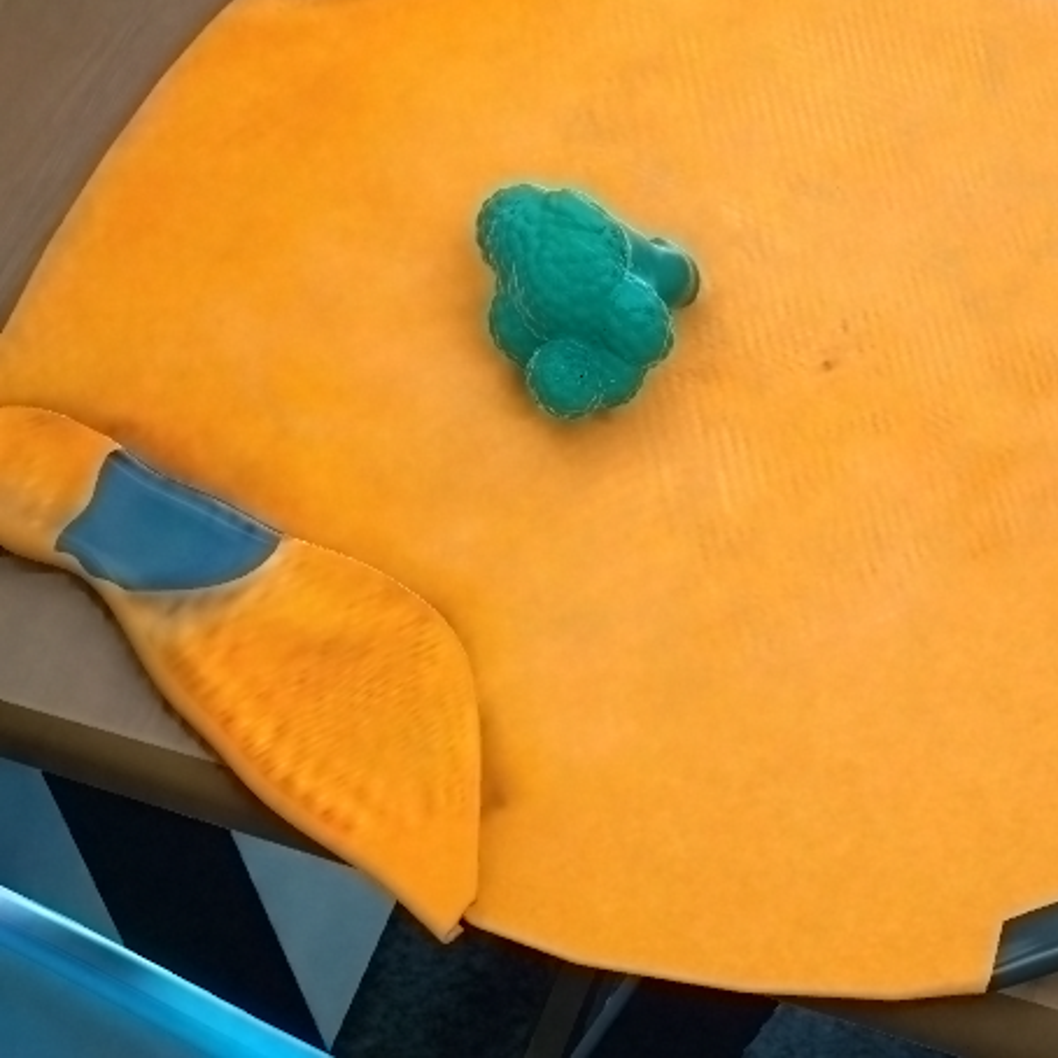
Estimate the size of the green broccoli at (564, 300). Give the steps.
Real span ≈ 3.7 cm
Endpoints: (526, 370), (611, 217)
Span in the image = √((611 − 526)² + (370 − 217)²) = 175 px
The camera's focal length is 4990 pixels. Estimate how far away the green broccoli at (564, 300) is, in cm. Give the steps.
Distance = focal length × real span ÷ span in the image = 4990 × 3.7 ÷ 175 = 105.5 cm
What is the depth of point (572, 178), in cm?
110.7
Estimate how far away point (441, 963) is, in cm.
190.5
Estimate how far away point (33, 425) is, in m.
1.04
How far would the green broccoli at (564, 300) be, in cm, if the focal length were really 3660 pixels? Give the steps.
Distance = focal length × real span ÷ span in the image = 3660 × 3.7 ÷ 175 = 77.4 cm
